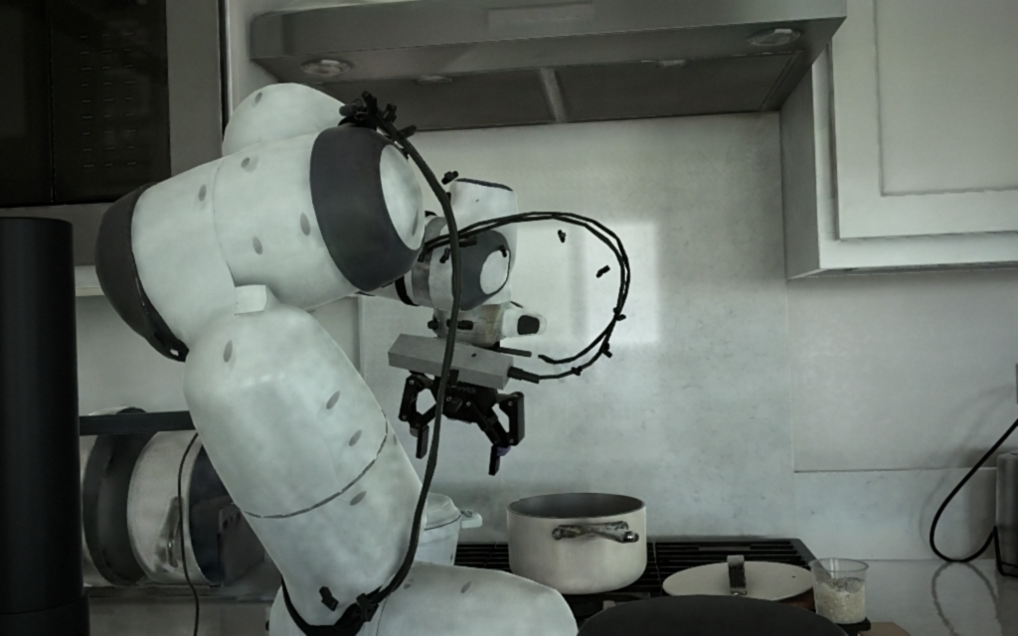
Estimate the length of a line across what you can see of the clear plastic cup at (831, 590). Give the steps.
True size ≈ 6.0 cm
Edges: (813, 589), (865, 592)
Size in the image = sqrt((865 - 813)^2 + (592 - 589)^2) = 52 px
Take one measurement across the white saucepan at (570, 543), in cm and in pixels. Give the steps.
True size ≈ 19.2 cm
Edges: (508, 545), (646, 541)
Size in the image = sqrt((646 - 508)^2 + (545 - 541)^2) = 138 px
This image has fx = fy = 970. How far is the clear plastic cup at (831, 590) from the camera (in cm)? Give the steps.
Distance = focal length * true size / size in the image = 970 * 6.0 / 52 = 111.9 cm
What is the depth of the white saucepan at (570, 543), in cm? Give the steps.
Distance = focal length * true size / size in the image = 970 * 19.2 / 138 = 135.0 cm
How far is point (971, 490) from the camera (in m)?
1.636
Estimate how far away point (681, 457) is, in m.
1.691
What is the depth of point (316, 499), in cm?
58.2
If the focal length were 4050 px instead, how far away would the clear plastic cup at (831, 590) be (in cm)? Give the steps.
Distance = focal length * true size / size in the image = 4050 * 6.0 / 52 = 467.3 cm
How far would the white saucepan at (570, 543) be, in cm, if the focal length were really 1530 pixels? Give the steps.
Distance = focal length * true size / size in the image = 1530 * 19.2 / 138 = 212.9 cm
